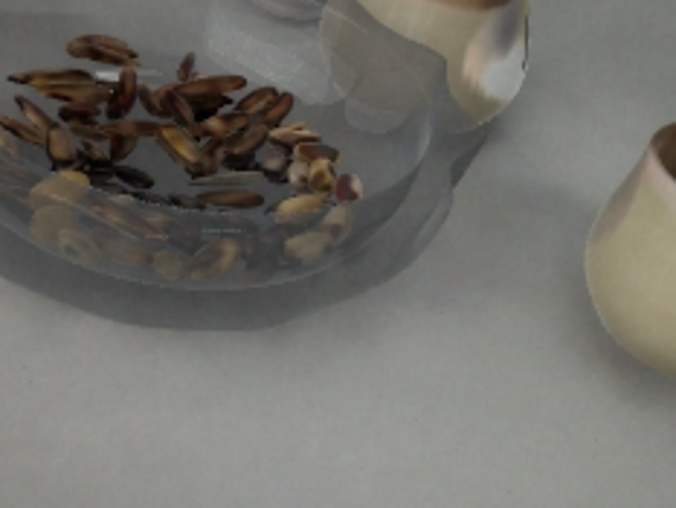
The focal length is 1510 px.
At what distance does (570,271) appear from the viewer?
1.670 ft

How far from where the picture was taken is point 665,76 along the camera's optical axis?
655mm

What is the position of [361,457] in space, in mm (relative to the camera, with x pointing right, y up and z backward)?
(6, -55, -410)

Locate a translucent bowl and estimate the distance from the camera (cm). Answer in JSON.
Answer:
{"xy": [236, 1], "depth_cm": 52.3}

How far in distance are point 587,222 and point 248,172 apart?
0.13m

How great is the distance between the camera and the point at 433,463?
415 mm

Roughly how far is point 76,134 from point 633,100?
254mm

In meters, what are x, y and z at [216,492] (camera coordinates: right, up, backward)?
(-0.031, -0.060, -0.388)

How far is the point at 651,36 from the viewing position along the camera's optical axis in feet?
2.26

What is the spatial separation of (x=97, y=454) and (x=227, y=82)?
0.529 feet

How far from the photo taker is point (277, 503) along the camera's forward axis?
389 mm

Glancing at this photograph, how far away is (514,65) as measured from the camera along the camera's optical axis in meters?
0.55

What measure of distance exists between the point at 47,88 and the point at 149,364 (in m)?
0.12

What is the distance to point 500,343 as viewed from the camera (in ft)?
1.53

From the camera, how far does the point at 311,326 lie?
1.485 ft
